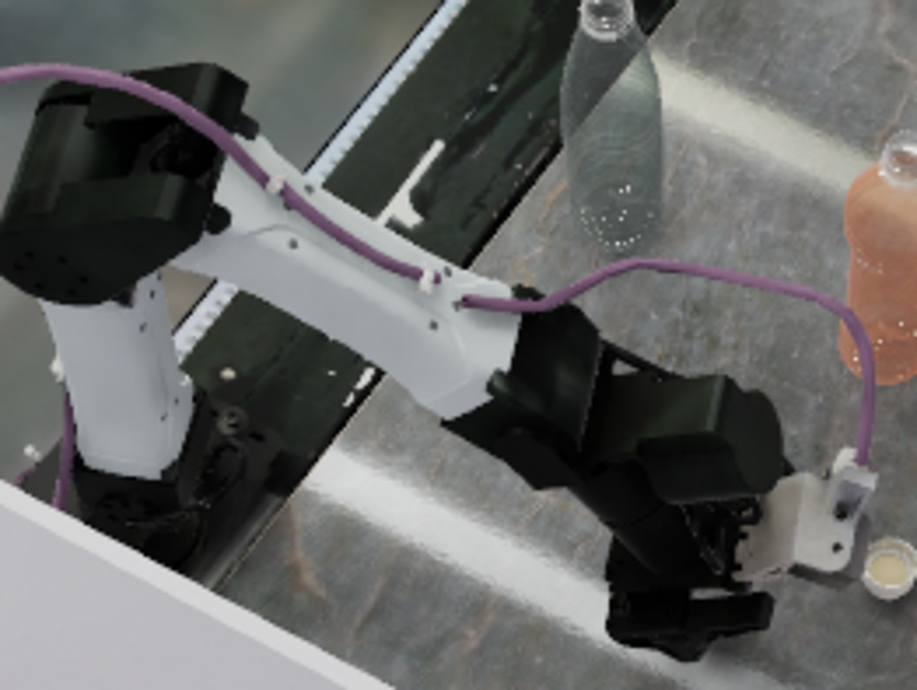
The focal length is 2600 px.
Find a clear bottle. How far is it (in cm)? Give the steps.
Position in the image: (614, 57)
Endpoints: (560, 126), (665, 126)
Apparent size = 665 - 560 = 105 px
True size ≈ 6.5 cm
Depth = focal length × true size / apparent size = 2600 × 6.5 / 105 = 161.0 cm
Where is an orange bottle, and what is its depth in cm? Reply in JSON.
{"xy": [901, 253], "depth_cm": 153.0}
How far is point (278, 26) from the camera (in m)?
1.803
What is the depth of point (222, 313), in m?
1.698
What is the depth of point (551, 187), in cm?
174.6
